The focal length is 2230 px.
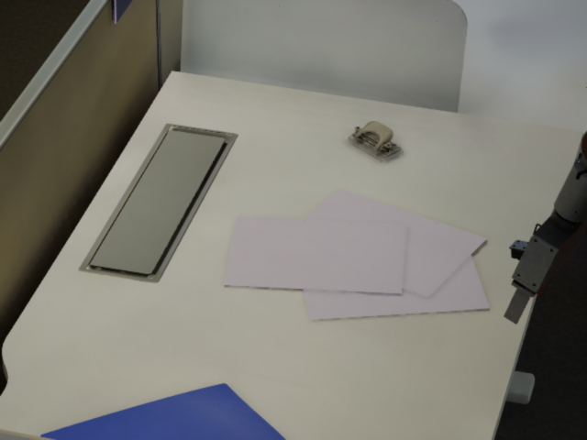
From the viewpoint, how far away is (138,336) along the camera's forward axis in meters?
3.58

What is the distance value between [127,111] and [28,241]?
52.2 centimetres

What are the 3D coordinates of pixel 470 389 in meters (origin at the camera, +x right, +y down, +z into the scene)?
(0.277, 0.264, 3.478)

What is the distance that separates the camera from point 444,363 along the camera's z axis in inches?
139.09

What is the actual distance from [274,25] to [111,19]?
369 millimetres

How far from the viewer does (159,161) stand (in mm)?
4026

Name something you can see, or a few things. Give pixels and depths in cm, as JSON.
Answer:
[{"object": "pale lavender sheet", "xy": [304, 260], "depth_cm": 375.8}]

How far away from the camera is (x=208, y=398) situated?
11.209 ft

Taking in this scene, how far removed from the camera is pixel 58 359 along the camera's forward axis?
3.52 m

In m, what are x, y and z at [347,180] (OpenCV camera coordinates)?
(0.096, -0.071, 3.986)

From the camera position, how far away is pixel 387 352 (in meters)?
3.56

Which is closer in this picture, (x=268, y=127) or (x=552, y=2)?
(x=268, y=127)

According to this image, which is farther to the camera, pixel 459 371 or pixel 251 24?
pixel 251 24

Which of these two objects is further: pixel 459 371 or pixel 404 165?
pixel 404 165

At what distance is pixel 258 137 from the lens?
13.463ft

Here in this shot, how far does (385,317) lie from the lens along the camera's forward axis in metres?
3.63

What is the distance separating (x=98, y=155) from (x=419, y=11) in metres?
0.65

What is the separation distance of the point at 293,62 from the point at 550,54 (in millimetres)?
562
